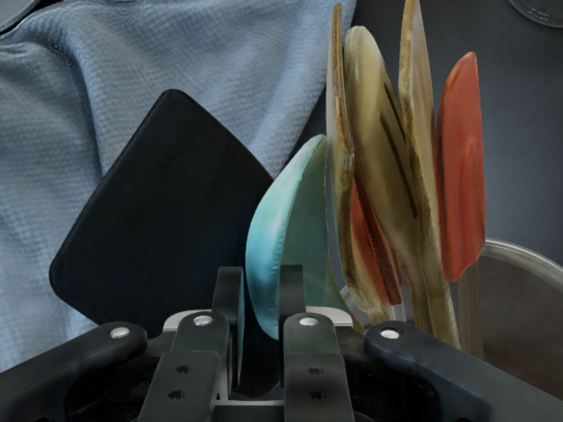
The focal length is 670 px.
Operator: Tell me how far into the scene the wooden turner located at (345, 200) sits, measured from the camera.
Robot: ~7.1in
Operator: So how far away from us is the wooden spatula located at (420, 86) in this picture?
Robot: ~8.8in
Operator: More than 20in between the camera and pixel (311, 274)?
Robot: no
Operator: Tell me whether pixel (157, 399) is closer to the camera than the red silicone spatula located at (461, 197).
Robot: yes
